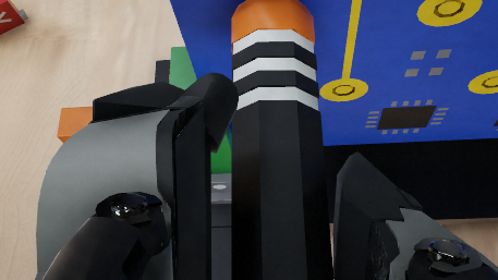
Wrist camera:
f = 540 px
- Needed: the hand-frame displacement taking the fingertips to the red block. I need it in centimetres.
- left by 14.9 centimetres, then up by 0.9 centimetres, then forward by 20.1 centimetres
